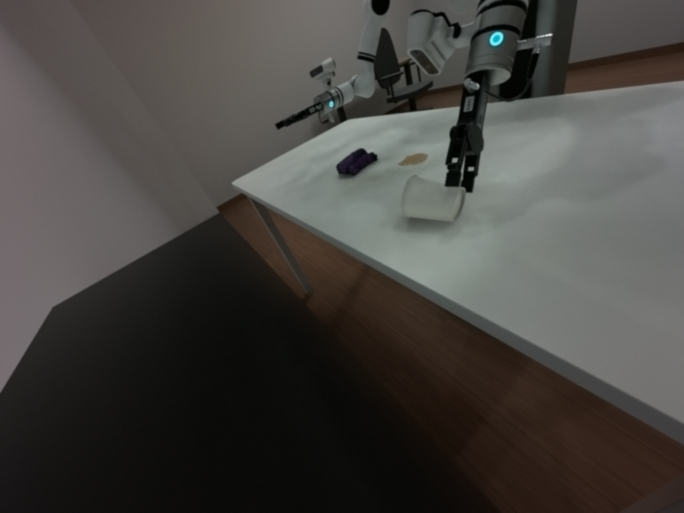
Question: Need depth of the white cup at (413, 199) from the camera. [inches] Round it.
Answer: Roughly 16 in

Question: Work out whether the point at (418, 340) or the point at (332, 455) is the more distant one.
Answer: The point at (418, 340)

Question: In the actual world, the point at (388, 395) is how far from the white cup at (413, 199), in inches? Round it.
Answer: Roughly 32 in

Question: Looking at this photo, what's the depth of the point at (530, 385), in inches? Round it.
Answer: Roughly 33 in

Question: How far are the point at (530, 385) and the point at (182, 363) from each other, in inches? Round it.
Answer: Roughly 65 in

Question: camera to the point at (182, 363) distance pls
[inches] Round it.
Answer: Roughly 57 in

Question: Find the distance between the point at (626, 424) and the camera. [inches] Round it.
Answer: Roughly 27 in

